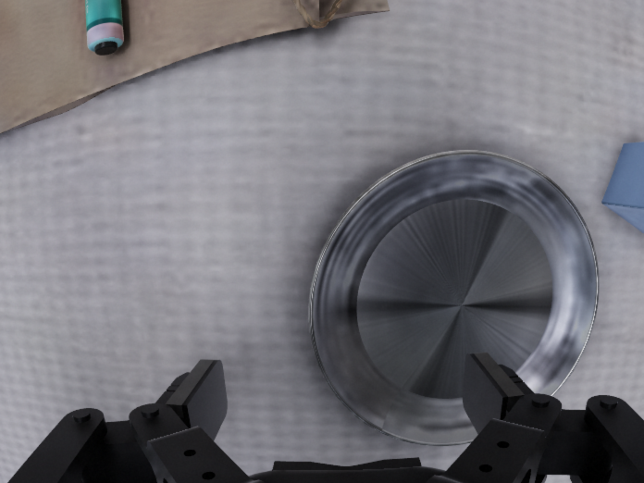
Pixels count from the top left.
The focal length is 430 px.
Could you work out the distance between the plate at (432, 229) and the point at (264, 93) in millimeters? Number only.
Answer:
92
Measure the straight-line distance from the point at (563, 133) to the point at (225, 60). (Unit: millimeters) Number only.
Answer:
157
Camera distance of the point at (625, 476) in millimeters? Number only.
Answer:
63
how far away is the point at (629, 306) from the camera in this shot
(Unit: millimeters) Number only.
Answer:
185
